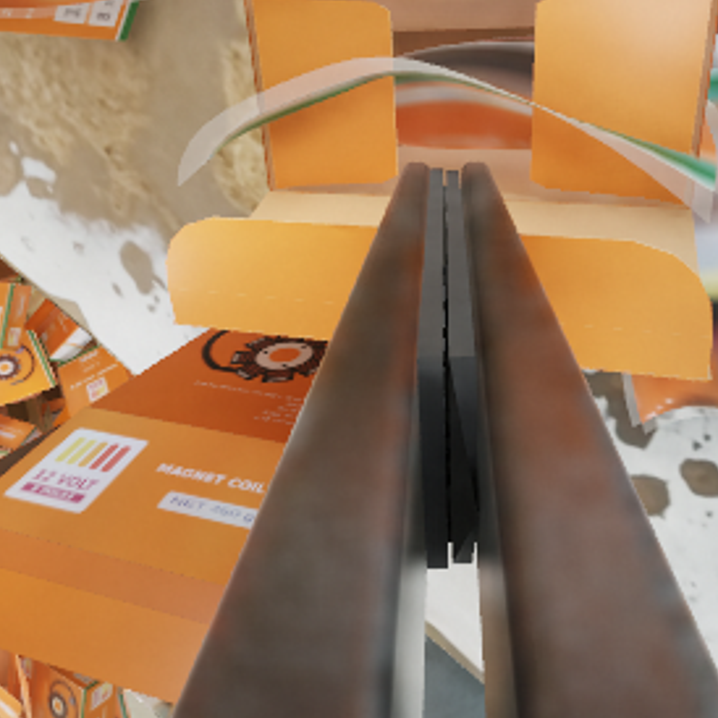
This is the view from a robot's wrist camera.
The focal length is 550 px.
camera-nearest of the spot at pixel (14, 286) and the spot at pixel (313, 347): spot at pixel (313, 347)
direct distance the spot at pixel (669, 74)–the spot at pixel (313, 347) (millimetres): 177
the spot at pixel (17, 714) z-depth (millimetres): 974
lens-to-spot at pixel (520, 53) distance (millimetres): 134
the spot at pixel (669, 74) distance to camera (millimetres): 94
